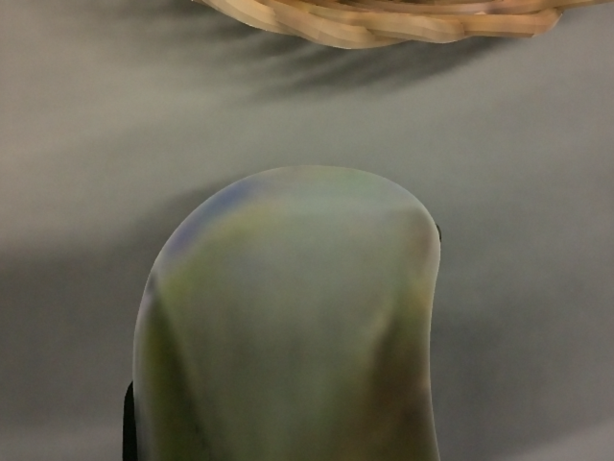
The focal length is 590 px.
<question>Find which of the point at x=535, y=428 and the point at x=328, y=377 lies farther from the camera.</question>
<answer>The point at x=535, y=428.</answer>
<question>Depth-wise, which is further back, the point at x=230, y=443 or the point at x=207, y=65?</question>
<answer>The point at x=207, y=65.</answer>
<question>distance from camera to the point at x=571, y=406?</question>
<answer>About 7 in.</answer>
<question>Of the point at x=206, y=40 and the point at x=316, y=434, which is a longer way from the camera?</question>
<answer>The point at x=206, y=40.</answer>
